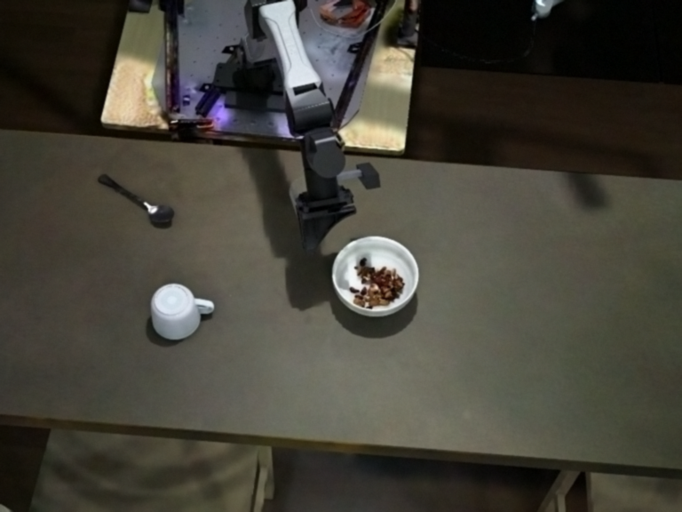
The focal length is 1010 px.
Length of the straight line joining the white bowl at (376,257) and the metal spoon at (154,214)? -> Best guess: 0.46 m.
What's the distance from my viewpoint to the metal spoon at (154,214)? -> I'd estimate 2.03 m.
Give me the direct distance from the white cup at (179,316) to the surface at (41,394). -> They're about 0.29 m apart.
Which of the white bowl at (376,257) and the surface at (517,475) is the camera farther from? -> I'd go with the surface at (517,475).
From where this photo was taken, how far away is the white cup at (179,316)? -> It's about 1.83 m away.
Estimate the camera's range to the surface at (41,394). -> Roughly 1.82 m from the viewpoint.
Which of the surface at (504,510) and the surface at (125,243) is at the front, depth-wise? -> It's the surface at (125,243).
